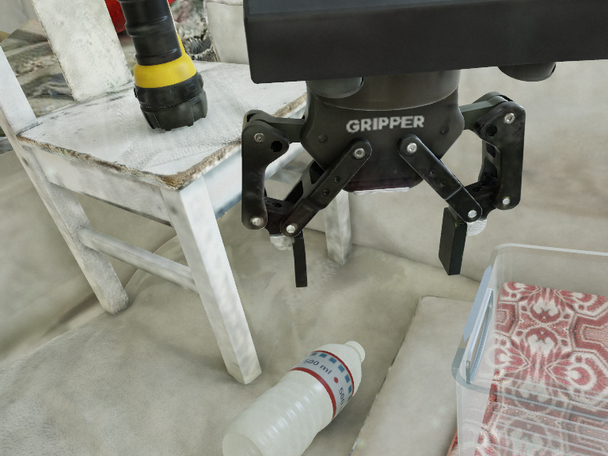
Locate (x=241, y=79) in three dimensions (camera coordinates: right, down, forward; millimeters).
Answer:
(-76, -181, 567)

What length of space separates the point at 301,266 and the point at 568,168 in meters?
0.349

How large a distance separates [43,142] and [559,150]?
0.531 m

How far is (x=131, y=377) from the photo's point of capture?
1.734 ft

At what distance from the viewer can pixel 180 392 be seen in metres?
0.511

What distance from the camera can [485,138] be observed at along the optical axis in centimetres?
23.3

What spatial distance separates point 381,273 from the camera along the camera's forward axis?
644 mm

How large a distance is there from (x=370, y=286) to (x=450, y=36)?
52.8cm

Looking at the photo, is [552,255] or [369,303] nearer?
[552,255]

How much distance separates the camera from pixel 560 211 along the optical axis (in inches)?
20.39

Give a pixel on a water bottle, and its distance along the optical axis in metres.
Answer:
(320, 380), 0.452 metres

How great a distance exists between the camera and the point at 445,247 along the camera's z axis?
283mm

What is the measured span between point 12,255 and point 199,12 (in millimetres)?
449

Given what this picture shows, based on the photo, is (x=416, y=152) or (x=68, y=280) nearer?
(x=416, y=152)

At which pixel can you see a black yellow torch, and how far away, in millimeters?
(172, 93), 442 millimeters

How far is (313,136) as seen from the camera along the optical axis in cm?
23.0

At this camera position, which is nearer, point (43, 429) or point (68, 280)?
point (43, 429)

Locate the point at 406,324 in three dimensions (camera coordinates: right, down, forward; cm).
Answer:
(12.9, 12.1, 58.6)

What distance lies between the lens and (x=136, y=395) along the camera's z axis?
0.510 m
